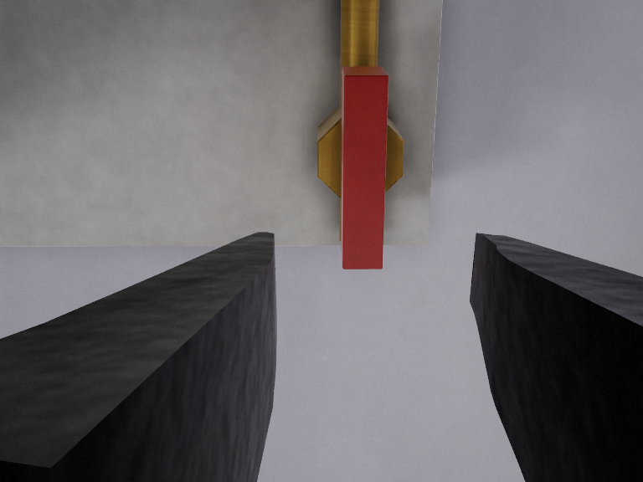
Input: Can you tell how far point (234, 160) is from the camera (millimetres)?
Output: 151 millimeters
Input: Camera-to-point (316, 84) range (millimetres)?
Output: 145 millimeters
Input: Which has more distance from the camera: point (234, 53) or point (452, 424)?
Output: point (452, 424)
Input: Distance of point (406, 315) from the lens (millimetres)?
Output: 219 millimeters
Input: How far away from the viewer does point (359, 84) sit (millimetres)?
Output: 116 millimeters
